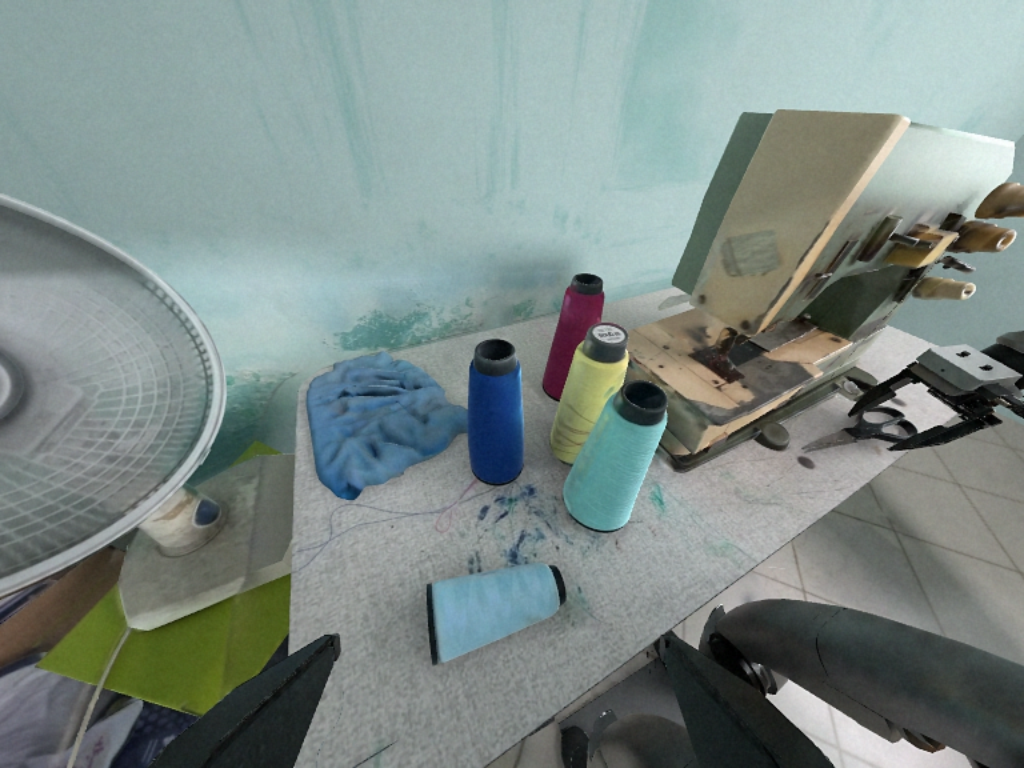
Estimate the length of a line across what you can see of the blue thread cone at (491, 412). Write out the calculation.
Real size ≈ 5.3 cm
Endpoints: (466, 412), (522, 412)
Size in pixels = 522 − 466 = 56 px
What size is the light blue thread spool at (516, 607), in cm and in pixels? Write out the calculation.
Real size ≈ 10.7 cm
Endpoints: (428, 625), (566, 597)
Size in pixels = √((566 − 428)² + (625 − 597)²) = 141 px
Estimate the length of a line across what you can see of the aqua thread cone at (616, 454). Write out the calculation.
Real size ≈ 5.3 cm
Endpoints: (585, 442), (647, 466)
Size in pixels = √((647 − 585)² + (466 − 442)²) = 66 px
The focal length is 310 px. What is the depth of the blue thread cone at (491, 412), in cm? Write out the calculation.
Depth = focal length × real size / size in pixels = 310 × 5.3 / 56 = 29.3 cm
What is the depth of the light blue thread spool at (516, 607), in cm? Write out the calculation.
Depth = focal length × real size / size in pixels = 310 × 10.7 / 141 = 23.5 cm
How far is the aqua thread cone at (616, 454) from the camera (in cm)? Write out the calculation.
Depth = focal length × real size / size in pixels = 310 × 5.3 / 66 = 24.9 cm
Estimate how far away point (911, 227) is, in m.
0.286
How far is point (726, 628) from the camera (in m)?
0.495
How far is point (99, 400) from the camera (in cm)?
30.8
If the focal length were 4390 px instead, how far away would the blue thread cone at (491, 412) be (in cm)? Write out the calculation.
Depth = focal length × real size / size in pixels = 4390 × 5.3 / 56 = 415.5 cm
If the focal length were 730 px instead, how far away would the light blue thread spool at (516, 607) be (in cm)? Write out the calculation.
Depth = focal length × real size / size in pixels = 730 × 10.7 / 141 = 55.4 cm
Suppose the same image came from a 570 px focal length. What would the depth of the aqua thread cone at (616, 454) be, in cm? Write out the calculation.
Depth = focal length × real size / size in pixels = 570 × 5.3 / 66 = 45.8 cm
